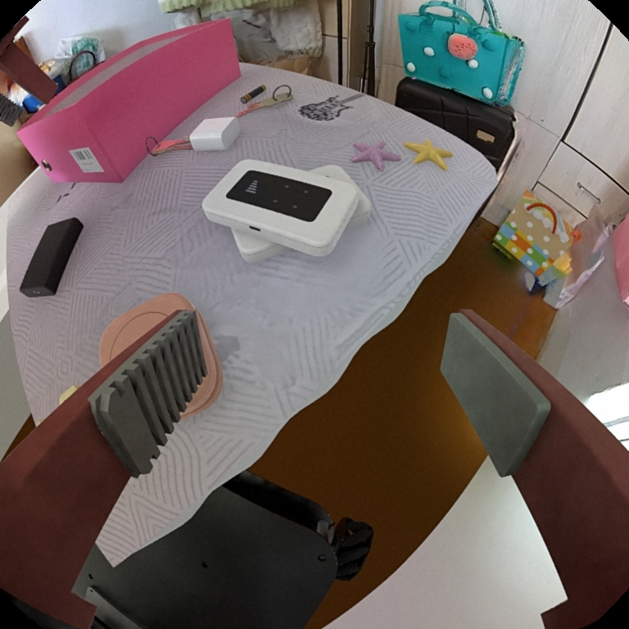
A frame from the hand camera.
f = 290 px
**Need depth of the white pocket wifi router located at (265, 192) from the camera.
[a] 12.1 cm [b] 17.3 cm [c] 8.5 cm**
[b]

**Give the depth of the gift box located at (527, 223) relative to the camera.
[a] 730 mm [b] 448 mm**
[a]

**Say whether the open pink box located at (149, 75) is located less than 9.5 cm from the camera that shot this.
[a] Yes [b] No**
[b]

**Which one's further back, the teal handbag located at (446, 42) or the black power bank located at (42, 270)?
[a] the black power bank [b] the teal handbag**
[b]

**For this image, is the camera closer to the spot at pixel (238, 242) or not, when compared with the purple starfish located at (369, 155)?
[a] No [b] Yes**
[b]

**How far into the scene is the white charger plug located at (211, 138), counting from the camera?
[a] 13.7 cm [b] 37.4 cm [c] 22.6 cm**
[c]

